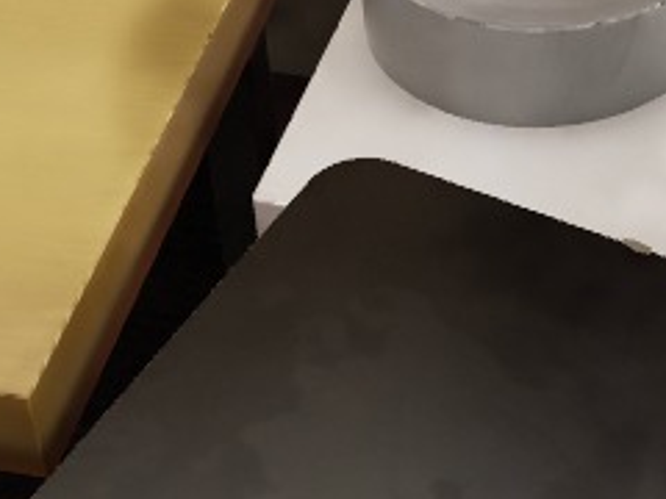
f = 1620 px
Operator: Checking: how far is pixel <201, 320> from my camera right now?
Robot: 46.5cm
Operator: Estimate depth: pixel <123, 117>.
Robot: 61.1cm
Operator: Check whether pixel <611, 497> lies at a greater depth than pixel <450, 234>.
Robot: no
Operator: Depth to pixel <81, 256>, please.
Robot: 56.0cm
Operator: Checking: how far is pixel <611, 497> from pixel <81, 256>?
Robot: 22.4cm
Operator: depth of pixel <620, 192>
Robot: 61.2cm
Operator: How far do you reckon pixel <201, 320> is from pixel <620, 192>?
Robot: 21.2cm
